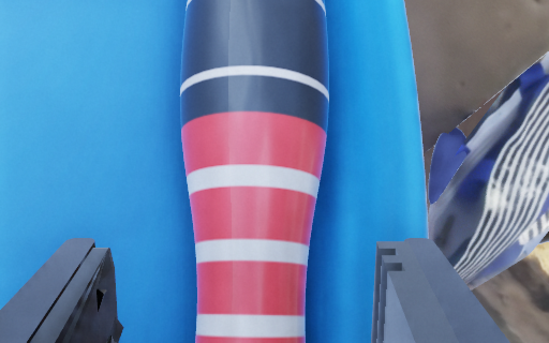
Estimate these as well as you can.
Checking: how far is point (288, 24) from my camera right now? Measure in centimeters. I'd estimate 11.4 centimeters.
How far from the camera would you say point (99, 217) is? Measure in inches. 4.8 inches.
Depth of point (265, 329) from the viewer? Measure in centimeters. Approximately 10.5 centimeters.
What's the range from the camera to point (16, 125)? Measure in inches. That's 4.7 inches.
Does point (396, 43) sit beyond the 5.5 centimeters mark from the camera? yes
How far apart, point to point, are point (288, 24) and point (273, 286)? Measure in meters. ~0.048 meters
